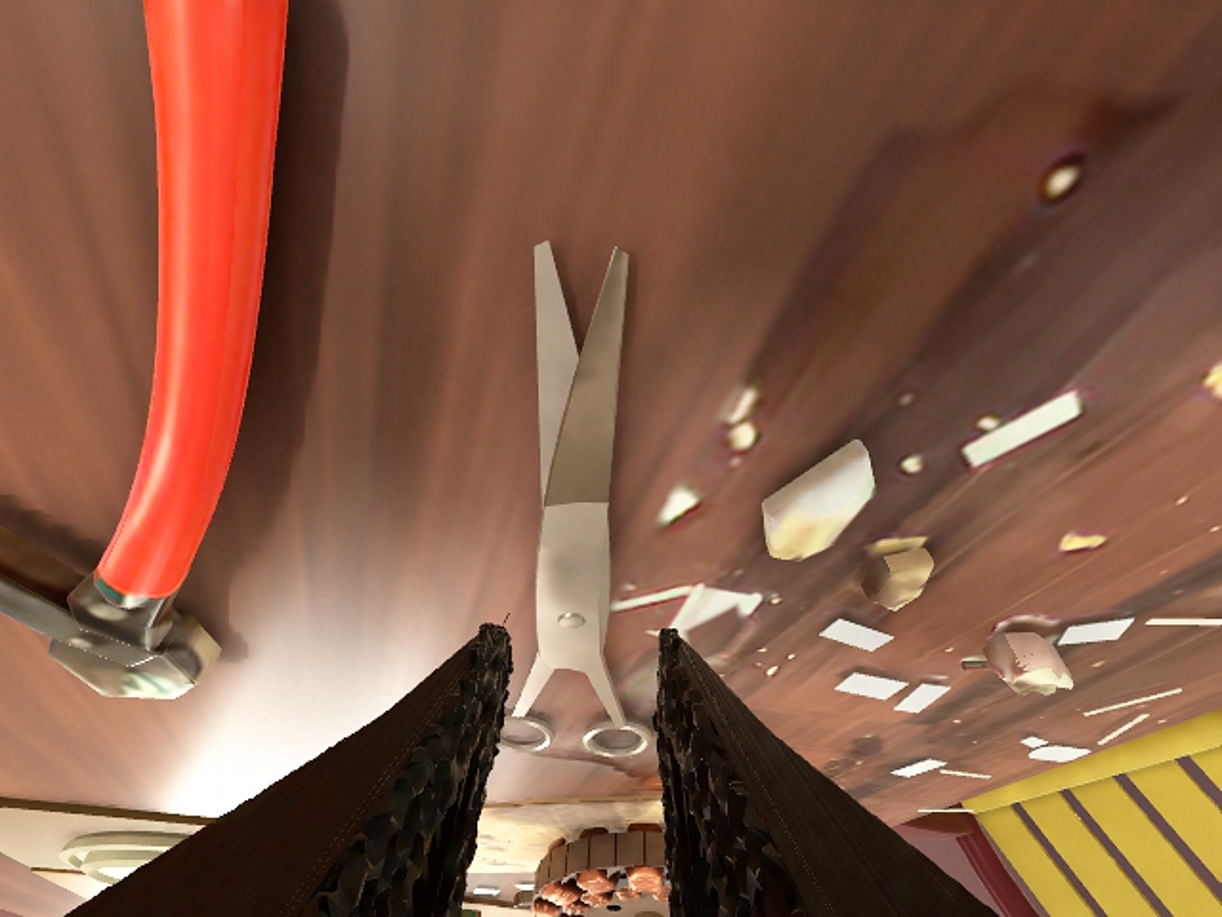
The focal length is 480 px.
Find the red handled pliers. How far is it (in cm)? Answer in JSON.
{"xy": [212, 216], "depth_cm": 5.5}
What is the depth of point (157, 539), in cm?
8.4
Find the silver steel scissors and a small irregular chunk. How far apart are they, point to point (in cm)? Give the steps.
Silver steel scissors: at (562, 572), depth: about 11.1 cm
Small irregular chunk: at (1022, 667), depth: about 12.6 cm
Gap across the image: about 12.3 cm
Depth gap = 12.6 - 11.1 = 1.5 cm
Straight-line distance = sqrt(gap across the image^2 + depth gap^2) = sqrt(12.3^2 + 1.5^2) = 12.4 cm
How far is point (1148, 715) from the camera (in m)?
0.163
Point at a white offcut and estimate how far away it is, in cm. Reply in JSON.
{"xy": [873, 640], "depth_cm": 13.3}
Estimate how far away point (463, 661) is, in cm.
7.6
